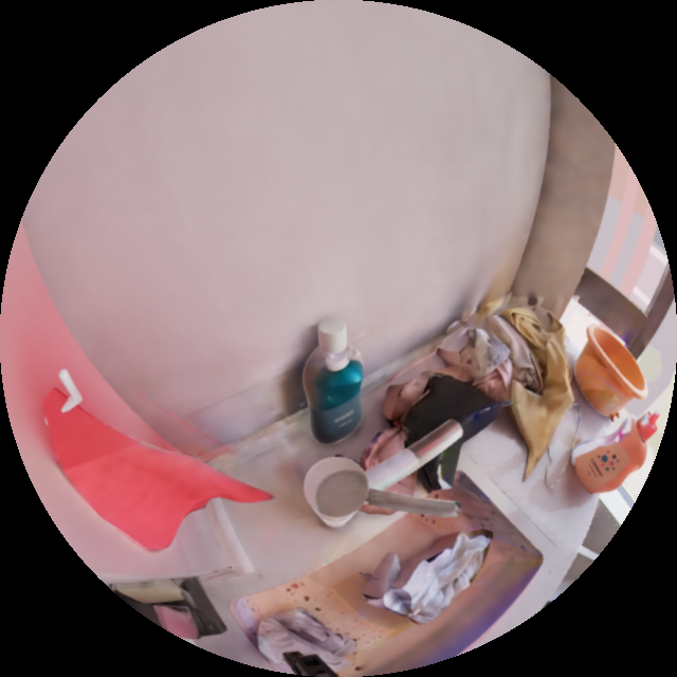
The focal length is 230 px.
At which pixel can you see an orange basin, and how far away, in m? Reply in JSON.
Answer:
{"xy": [596, 358], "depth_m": 0.365}

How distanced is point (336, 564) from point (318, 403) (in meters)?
0.342

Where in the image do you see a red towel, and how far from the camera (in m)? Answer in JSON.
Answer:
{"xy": [152, 512], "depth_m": 0.110}

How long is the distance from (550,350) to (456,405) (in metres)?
0.323

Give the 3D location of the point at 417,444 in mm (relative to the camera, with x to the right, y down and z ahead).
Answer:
(88, 119, 232)

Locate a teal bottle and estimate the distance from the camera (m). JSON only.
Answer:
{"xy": [344, 371], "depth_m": 0.293}

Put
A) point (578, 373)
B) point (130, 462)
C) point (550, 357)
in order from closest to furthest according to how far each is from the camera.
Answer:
point (130, 462), point (550, 357), point (578, 373)

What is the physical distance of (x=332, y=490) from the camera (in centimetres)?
13.4

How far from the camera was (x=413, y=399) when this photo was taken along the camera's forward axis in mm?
393

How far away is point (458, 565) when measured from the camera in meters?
0.226

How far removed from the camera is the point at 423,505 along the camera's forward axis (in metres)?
0.128

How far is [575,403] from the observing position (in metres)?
0.396

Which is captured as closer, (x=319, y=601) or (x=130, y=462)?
(x=130, y=462)

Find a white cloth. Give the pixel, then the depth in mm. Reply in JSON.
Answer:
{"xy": [423, 588], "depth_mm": 193}

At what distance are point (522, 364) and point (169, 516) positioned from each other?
0.608 m

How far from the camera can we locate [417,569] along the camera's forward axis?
220mm

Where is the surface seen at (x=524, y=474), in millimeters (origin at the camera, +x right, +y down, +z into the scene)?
(367, 268, 302)

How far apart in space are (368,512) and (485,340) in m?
0.375

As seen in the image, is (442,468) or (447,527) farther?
(447,527)

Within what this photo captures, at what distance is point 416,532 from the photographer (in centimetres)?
34.2

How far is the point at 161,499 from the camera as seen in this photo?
123mm
